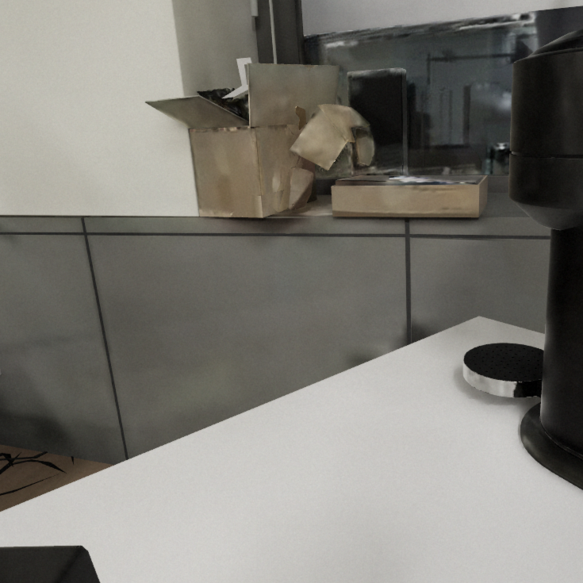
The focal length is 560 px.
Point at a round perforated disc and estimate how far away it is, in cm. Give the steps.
Pixel: (471, 377)
Edge pixels: (463, 371), (536, 392)
Apparent size = √((536 − 463)² + (392 − 371)²) = 76 px
True size ≈ 6.9 cm
Depth = focal length × true size ÷ apparent size = 560 × 6.9 ÷ 76 = 50.8 cm
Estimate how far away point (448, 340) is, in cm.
68.3
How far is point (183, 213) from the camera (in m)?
1.411
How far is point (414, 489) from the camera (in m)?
0.415
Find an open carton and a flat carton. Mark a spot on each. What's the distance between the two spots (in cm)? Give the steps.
Open carton: at (258, 159), depth ≈ 128.8 cm
Flat carton: at (418, 197), depth ≈ 120.0 cm
Gap across the image ≈ 37.4 cm
Depth gap = 128.8 − 120.0 = 8.8 cm
Total distance = √(gap across the image² + depth gap²) = √(37.4² + 8.8²) = 38.4 cm
